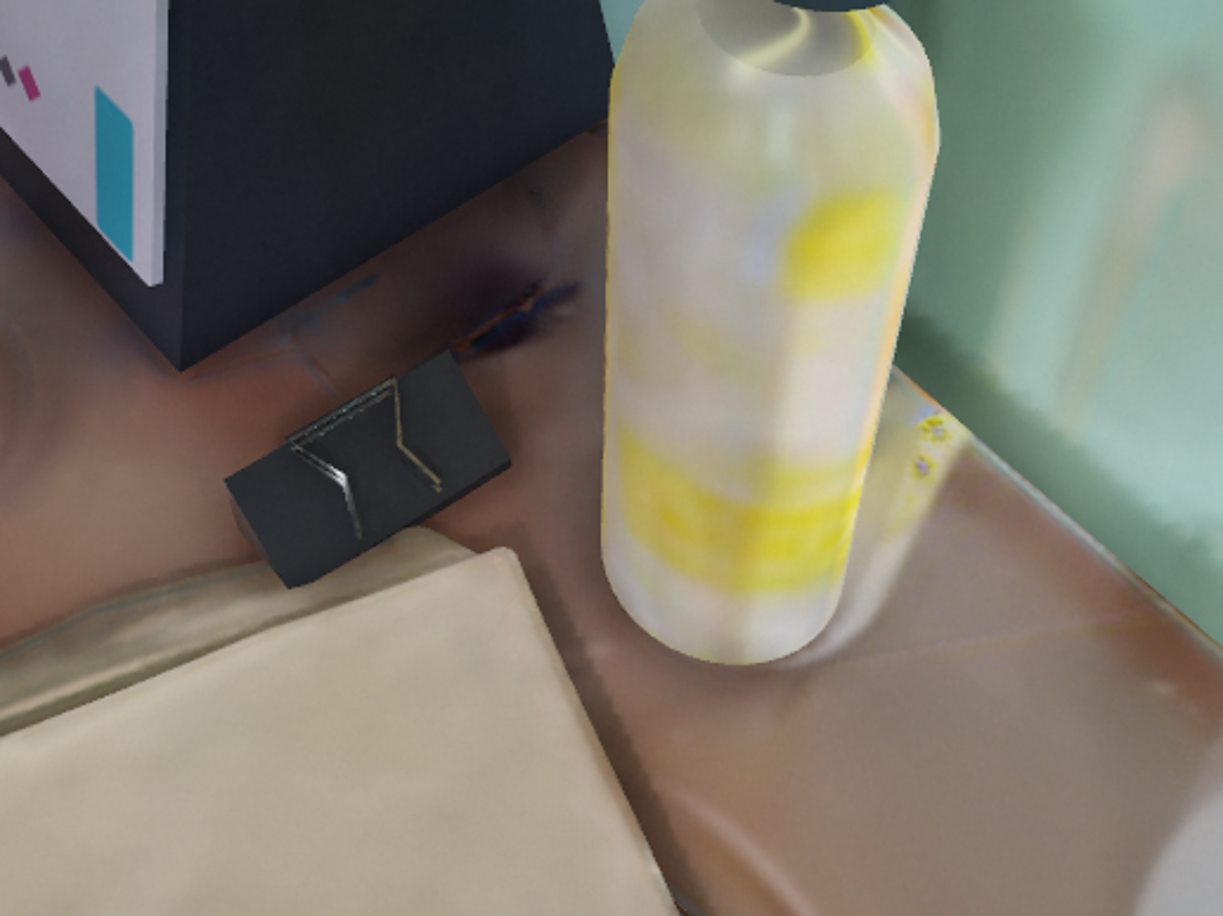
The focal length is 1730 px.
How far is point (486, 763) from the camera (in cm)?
20.4
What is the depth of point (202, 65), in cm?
21.0
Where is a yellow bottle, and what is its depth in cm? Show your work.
Position in the image: (784, 394)
Opposite edges: (605, 290), (894, 353)
Size in pixels = √((894 − 605)² + (353 − 290)²) = 296 px
Actual size ≈ 3.1 cm
Distance = focal length × actual size / size in pixels = 1730 × 3.1 / 296 = 18.1 cm
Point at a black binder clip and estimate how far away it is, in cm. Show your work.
Position in the image: (341, 476)
Opposite edges: (246, 541), (479, 407)
Size in pixels = √((479 − 246)² + (541 − 407)²) = 269 px
Actual size ≈ 3.5 cm
Distance = focal length × actual size / size in pixels = 1730 × 3.5 / 269 = 22.5 cm
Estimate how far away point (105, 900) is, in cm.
18.8
